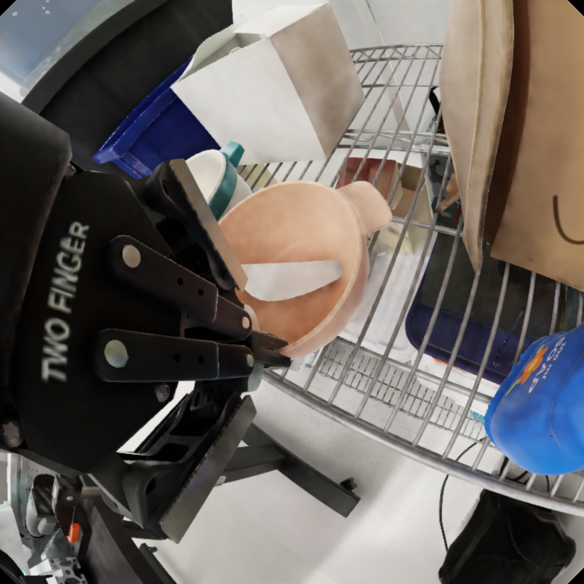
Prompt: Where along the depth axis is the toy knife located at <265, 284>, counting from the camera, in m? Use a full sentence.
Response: Along the camera's viewing axis, the toy knife located at <265, 284> is 0.179 m out.

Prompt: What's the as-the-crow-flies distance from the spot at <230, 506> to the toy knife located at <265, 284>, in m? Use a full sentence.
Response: The toy knife located at <265, 284> lies at a distance from the spot at <230, 506> of about 1.109 m.

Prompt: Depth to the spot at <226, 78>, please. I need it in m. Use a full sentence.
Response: Relative to the camera, the spot at <226, 78> sits at a depth of 0.188 m.

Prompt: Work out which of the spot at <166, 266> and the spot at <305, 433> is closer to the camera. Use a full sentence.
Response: Between the spot at <305, 433> and the spot at <166, 266>, the nearer to the camera turns out to be the spot at <166, 266>.

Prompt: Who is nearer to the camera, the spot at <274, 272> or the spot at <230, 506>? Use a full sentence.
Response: Looking at the spot at <274, 272> and the spot at <230, 506>, the camera sits closer to the spot at <274, 272>.

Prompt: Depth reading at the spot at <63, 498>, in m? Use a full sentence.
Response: From the lens, the spot at <63, 498> is about 0.143 m away.

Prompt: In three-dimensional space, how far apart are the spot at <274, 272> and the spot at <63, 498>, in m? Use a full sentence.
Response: Measured point to point, the spot at <274, 272> and the spot at <63, 498> are 0.294 m apart.

